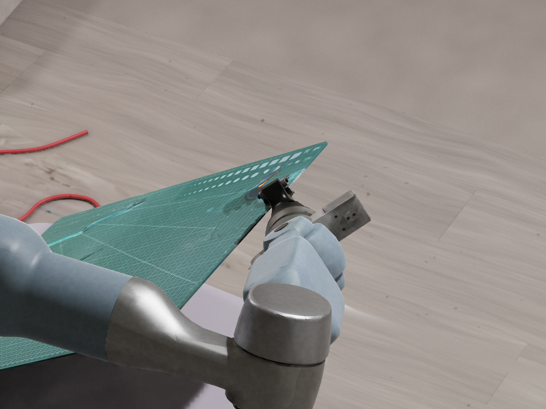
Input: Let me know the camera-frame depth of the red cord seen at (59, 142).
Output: 3.70m
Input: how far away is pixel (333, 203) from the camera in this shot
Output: 2.38m
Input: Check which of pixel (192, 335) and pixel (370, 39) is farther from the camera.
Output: pixel (370, 39)
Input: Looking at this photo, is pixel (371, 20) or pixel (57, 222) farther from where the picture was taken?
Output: pixel (371, 20)
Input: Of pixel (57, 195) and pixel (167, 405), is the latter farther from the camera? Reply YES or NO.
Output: NO
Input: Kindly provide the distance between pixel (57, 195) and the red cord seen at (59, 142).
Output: 0.15m
